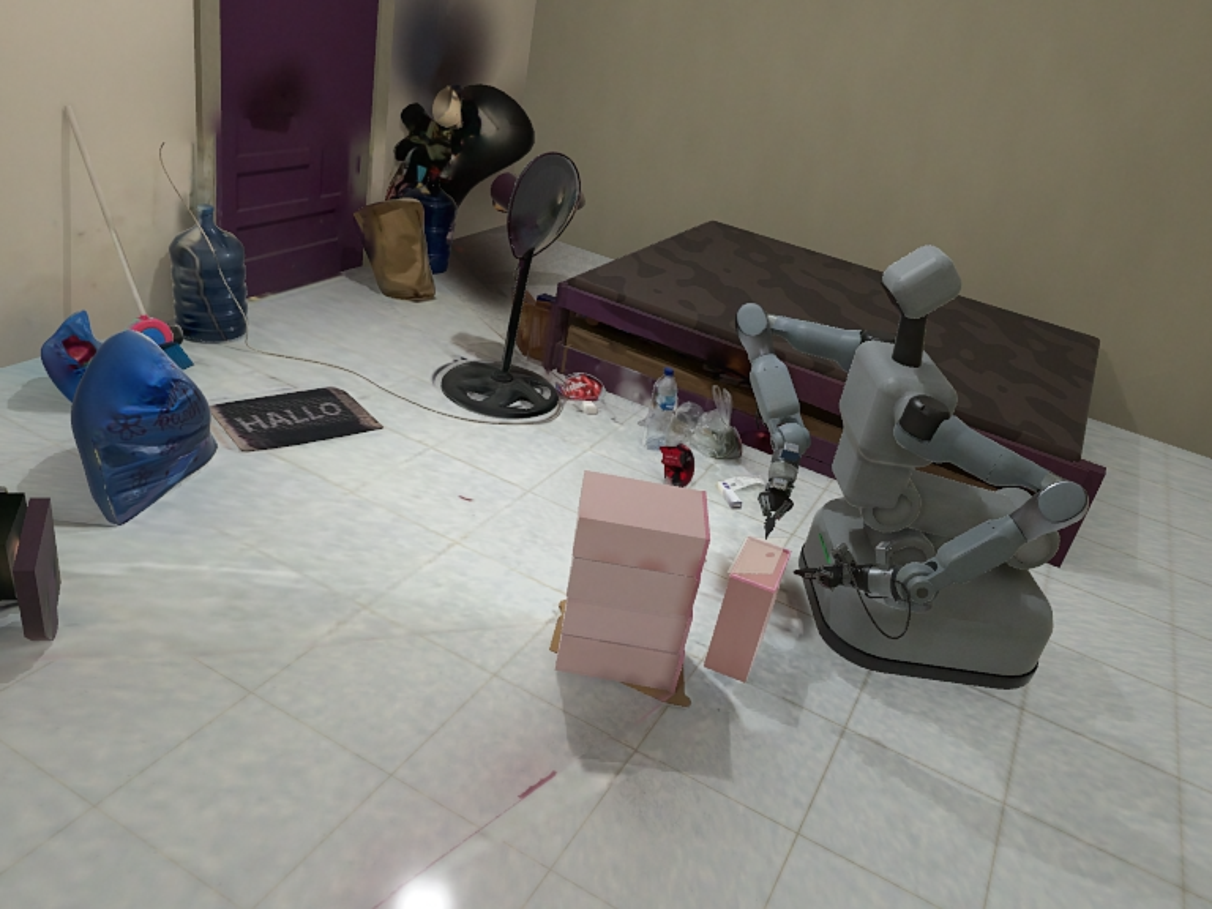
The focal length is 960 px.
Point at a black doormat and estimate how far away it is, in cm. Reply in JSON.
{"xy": [270, 423], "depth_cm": 317.2}
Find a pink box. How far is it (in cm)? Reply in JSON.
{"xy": [668, 595], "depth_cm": 224.2}
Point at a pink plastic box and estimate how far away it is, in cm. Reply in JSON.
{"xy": [736, 624], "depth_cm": 240.7}
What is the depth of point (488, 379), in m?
3.655
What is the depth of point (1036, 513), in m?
2.072
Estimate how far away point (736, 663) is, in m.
2.454
